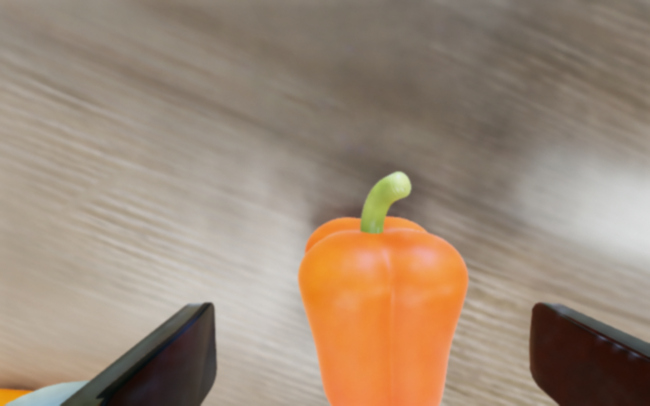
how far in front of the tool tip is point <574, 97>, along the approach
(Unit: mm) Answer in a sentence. The approach depth from the fingertips to point <574, 97> is about 11 mm.
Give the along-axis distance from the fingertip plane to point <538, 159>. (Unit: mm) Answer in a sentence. Point <538, 159> lies ahead of the gripper tips, along the gripper axis, by 14 mm.
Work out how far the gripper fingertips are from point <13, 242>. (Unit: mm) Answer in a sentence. The distance from the fingertips to point <13, 242> is 143 mm.
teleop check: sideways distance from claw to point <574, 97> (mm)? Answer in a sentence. The side offset from the fingertips to point <574, 97> works out to 78 mm right.
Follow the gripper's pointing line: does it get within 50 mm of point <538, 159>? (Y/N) N
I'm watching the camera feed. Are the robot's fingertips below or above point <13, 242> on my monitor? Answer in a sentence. The robot's fingertips appear below point <13, 242> in the photo.
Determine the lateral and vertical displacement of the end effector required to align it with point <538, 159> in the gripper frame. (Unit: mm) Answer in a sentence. To line the gripper up with point <538, 159> in its own frame, it should move 68 mm right and 53 mm up.
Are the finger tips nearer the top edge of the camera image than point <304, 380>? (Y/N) Y.
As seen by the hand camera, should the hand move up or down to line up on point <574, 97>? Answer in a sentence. To face point <574, 97> head-on, the arm should shift in its camera frame up.
